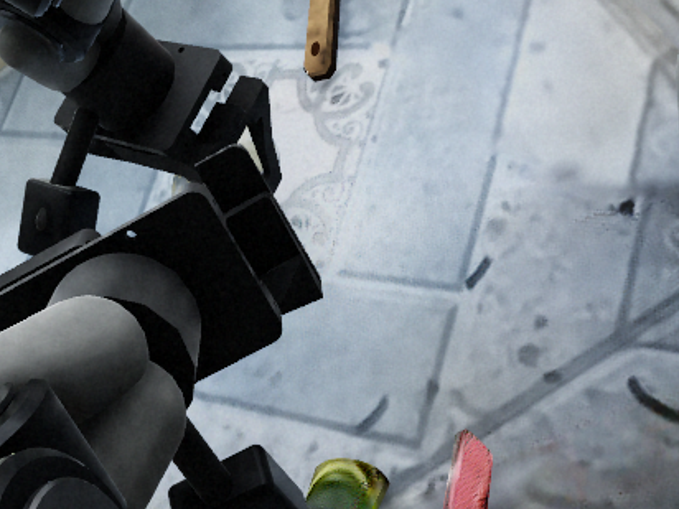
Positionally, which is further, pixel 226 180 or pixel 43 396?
pixel 226 180

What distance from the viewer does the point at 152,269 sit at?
1.308 ft

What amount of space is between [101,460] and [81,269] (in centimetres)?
8.2

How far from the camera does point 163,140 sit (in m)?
0.601

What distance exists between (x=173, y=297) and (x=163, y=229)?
0.095 feet

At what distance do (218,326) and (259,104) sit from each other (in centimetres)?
23.6

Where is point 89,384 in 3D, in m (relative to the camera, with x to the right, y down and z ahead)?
(-0.075, 0.039, 0.340)

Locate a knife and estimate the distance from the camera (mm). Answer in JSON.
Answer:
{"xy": [327, 60], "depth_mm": 757}

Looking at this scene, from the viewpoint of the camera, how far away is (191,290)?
0.413 metres

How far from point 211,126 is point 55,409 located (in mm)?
324

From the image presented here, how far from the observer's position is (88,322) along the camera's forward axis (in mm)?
346

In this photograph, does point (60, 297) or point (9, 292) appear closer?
point (60, 297)

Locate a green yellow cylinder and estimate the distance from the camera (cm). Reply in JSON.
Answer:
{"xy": [332, 504], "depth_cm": 60.2}

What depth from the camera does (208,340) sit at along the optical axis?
1.377ft

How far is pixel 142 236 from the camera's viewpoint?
1.330 feet

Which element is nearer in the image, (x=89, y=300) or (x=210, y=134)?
(x=89, y=300)

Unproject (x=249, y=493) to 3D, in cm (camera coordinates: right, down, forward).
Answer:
(-3.3, 8.7, 42.1)

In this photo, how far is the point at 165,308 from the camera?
0.376 meters

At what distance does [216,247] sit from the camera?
40.9 centimetres
